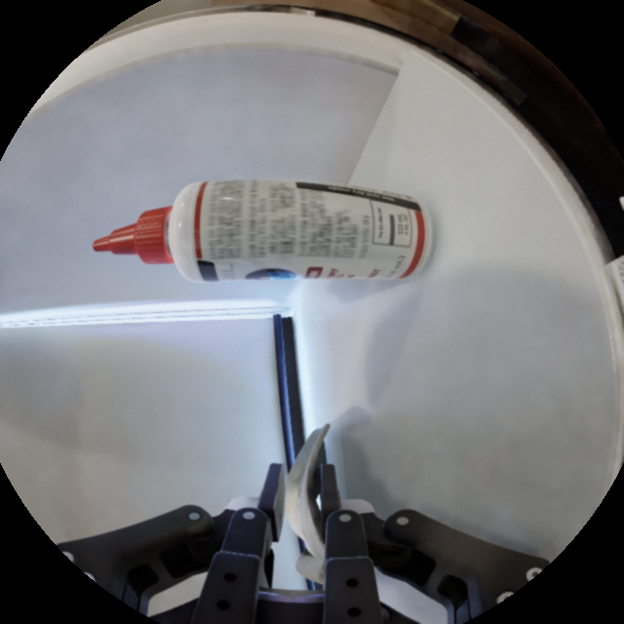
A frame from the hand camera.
> what depth is the surface at (430, 225) at
Roughly is fine. Reply in plain English.
The z-distance from the camera to the surface at (430, 225) is 3 inches.
> Find the depth of the small squeeze bottle at (275, 236). Roughly is fine. Reply in plain English.
The small squeeze bottle at (275, 236) is at a depth of 3 inches.
> How far is the surface at (238, 463) from me, looking through this camera? Roughly is fine. Reply in plain English.
From the viewpoint of this photo, the surface at (238, 463) is 14 inches away.
> The surface at (357, 565) is it farther from camera than the surface at (289, 352)?
no
> Quick one: depth of the surface at (176, 343)? Roughly is fine. Reply in plain English.
The distance from the camera to the surface at (176, 343) is 15 inches.
> what depth is the surface at (77, 392) at
Roughly is fine. Reply in plain English.
Seen from the camera, the surface at (77, 392) lies at a depth of 12 inches.
> Estimate the distance that separates the surface at (77, 392) and the small squeeze bottle at (275, 236). Roughly is fine. Reply in plain English.
The segment joining the surface at (77, 392) and the small squeeze bottle at (275, 236) has a length of 22 inches.
> Quick sanity check: the surface at (102, 346) more than 30 inches out from the camera?
no
